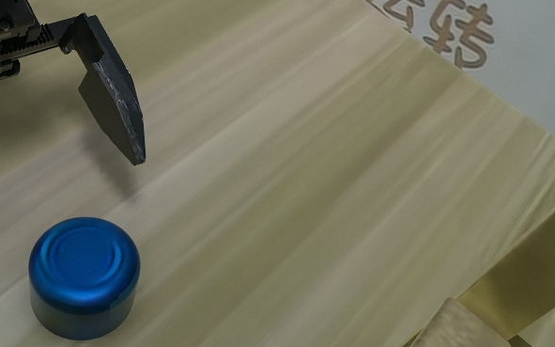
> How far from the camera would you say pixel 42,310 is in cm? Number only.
30.1
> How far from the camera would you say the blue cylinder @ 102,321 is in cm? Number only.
30.5
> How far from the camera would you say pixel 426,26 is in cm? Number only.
55.5
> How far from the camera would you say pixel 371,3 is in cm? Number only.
57.7
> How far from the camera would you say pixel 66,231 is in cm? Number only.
30.7
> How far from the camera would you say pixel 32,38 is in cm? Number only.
32.0
